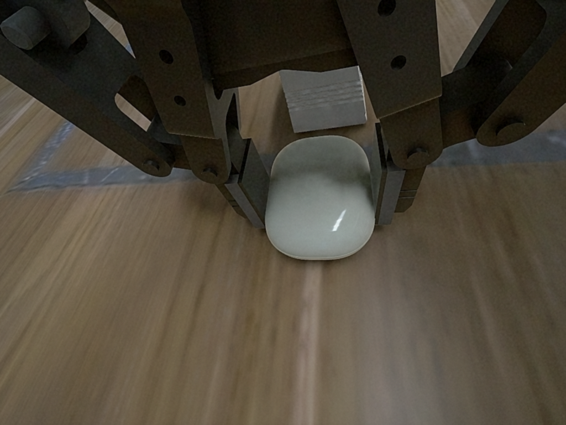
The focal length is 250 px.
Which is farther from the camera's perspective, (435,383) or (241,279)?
(241,279)

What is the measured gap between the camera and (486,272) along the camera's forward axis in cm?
9.7

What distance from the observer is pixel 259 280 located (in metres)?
0.116

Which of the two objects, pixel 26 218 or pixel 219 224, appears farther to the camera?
pixel 26 218

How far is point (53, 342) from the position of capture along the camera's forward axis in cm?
12.3

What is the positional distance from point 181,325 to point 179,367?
1.6 centimetres

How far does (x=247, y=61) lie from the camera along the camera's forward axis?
51mm

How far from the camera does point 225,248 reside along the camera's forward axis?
0.425 ft

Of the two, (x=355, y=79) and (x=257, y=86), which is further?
(x=257, y=86)

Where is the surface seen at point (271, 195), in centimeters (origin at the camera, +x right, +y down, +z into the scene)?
(-0.5, -0.7, 10.6)

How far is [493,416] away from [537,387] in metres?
0.017

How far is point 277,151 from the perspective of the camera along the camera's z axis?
158 mm

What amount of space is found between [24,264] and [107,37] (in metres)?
0.165

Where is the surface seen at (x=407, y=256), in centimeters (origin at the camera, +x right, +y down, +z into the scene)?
(5.3, 1.9, 10.7)

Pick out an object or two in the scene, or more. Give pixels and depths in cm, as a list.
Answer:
- small white case [335,201]: 9.4 cm

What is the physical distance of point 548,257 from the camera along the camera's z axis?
9.5 centimetres

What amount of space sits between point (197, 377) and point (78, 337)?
0.225 feet

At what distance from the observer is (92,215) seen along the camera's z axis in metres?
0.166
